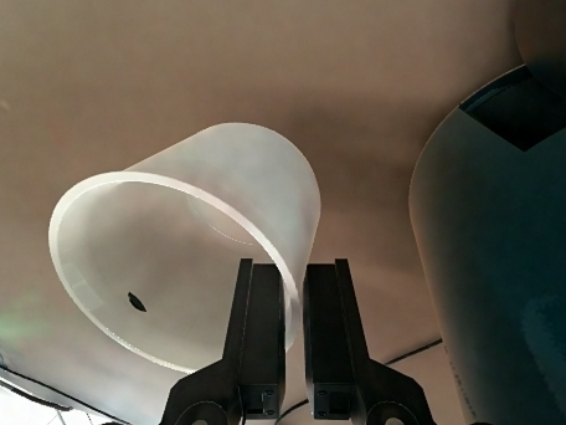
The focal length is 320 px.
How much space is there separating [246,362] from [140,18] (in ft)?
1.15

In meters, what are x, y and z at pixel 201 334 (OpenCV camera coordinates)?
(-0.039, 0.059, 0.155)

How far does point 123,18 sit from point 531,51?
35.3cm

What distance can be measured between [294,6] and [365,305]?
34.7 cm

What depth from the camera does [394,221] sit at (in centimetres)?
34.6

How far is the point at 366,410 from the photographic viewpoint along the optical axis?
77 mm

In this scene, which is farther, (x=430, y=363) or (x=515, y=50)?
(x=430, y=363)

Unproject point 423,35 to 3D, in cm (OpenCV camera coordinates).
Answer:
(11.8, -14.8, 25.7)

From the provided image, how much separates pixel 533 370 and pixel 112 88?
421 millimetres

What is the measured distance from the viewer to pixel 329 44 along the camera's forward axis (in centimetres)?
27.9

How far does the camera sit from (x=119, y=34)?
1.071 feet

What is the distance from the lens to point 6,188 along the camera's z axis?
49.1 cm

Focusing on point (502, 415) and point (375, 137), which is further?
point (375, 137)

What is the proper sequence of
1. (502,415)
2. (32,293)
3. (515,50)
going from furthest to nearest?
1. (32,293)
2. (515,50)
3. (502,415)

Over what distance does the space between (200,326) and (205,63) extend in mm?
263

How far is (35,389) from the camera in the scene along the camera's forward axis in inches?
33.14

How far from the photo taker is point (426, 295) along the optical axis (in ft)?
1.25

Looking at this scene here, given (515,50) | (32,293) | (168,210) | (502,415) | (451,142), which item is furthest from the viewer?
(32,293)

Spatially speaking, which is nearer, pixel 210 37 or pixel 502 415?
pixel 502 415

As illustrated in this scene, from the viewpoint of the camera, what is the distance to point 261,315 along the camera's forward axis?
10.0 cm

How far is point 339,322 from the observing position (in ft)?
0.32

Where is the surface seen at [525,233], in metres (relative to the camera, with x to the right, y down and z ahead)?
(0.095, 0.008, 0.121)

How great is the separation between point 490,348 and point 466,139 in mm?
139
